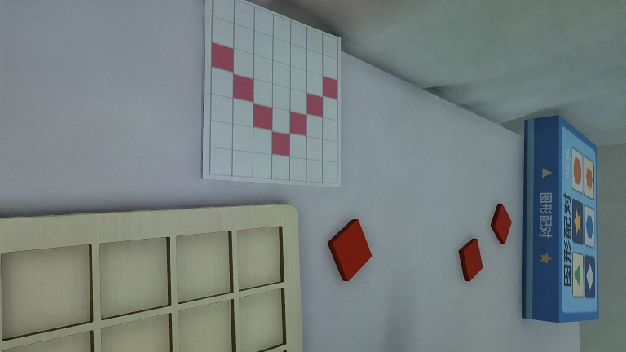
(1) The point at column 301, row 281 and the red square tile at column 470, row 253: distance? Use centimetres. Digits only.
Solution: 18.0
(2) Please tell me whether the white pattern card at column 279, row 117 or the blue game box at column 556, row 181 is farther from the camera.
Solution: blue game box
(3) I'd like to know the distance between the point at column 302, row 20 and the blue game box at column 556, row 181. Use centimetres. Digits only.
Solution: 29.9
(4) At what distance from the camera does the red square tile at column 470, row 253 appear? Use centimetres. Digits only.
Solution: 36.7
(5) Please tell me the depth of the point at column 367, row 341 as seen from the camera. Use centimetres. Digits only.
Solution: 27.8
